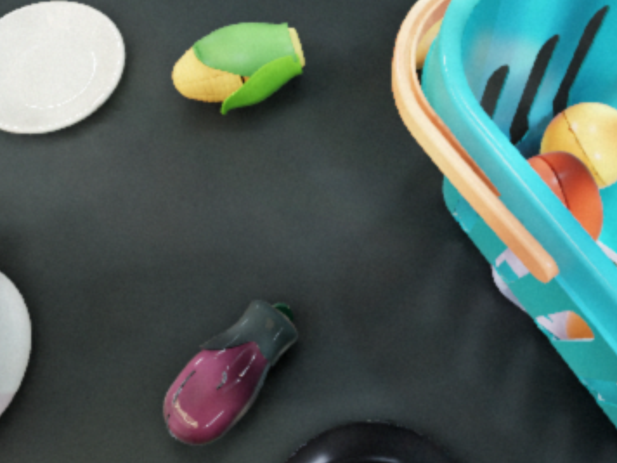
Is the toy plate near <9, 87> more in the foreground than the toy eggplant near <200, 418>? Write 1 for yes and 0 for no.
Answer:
0
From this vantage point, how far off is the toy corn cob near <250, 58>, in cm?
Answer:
26.0 cm
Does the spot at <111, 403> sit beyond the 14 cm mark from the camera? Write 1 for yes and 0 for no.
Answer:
1
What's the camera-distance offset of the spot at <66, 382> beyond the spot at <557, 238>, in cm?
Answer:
12.8 cm
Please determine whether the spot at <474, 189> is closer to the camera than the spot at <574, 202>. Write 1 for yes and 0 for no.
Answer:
1
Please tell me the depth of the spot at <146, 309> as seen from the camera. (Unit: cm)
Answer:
25.9 cm
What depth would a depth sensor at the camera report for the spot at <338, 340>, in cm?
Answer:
24.4 cm
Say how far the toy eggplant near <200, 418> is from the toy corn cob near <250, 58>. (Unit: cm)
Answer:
18.8 cm
